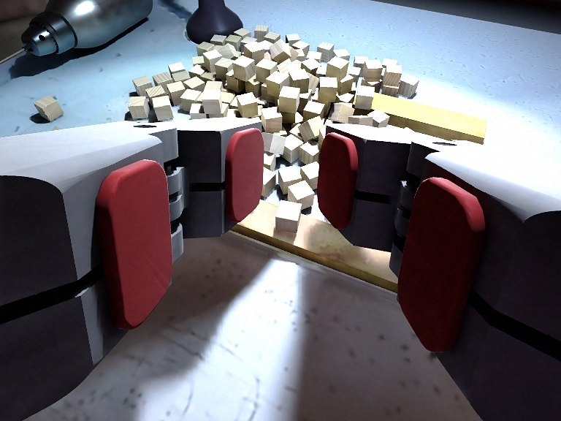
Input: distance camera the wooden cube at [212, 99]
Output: Roughly 7.8 inches from the viewpoint.
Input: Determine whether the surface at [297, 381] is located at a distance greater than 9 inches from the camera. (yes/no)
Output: No.
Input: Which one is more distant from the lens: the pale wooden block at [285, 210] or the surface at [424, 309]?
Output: The pale wooden block at [285, 210] is the farther one.
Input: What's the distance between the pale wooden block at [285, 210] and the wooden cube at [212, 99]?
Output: About 3.5 inches, straight-line.
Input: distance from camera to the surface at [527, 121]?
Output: Maybe 8.7 inches.
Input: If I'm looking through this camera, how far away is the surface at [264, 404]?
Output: About 4.7 inches.
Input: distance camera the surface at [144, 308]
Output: Roughly 2.6 inches from the viewpoint.
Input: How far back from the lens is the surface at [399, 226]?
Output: Depth: 3.7 inches.
